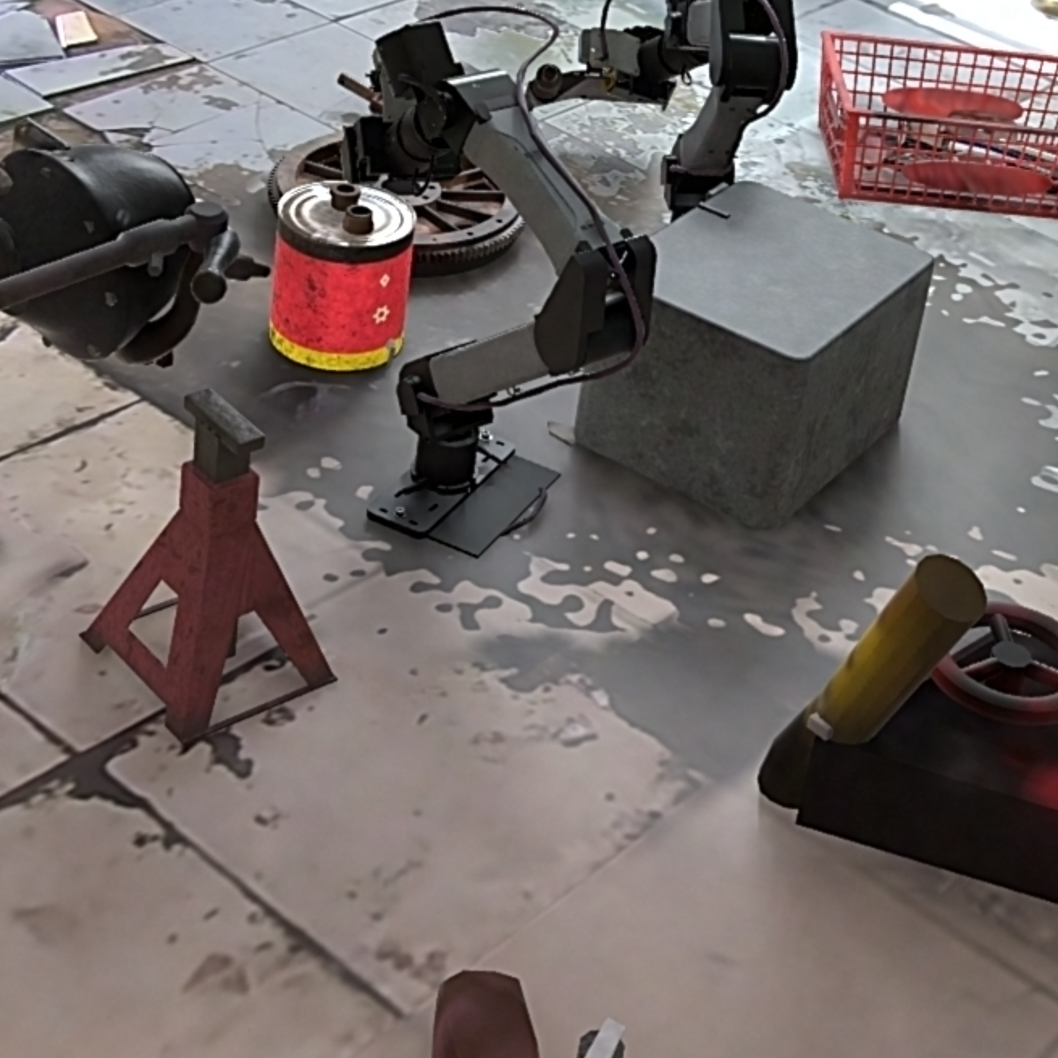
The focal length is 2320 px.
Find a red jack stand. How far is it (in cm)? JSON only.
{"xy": [226, 556], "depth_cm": 202.8}
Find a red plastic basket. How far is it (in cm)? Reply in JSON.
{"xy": [1002, 178], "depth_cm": 315.7}
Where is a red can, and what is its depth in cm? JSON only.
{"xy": [320, 307], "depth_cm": 253.4}
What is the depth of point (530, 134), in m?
2.183
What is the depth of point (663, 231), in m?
2.529
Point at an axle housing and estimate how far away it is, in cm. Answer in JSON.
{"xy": [91, 259], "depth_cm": 197.3}
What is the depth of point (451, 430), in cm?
235.8
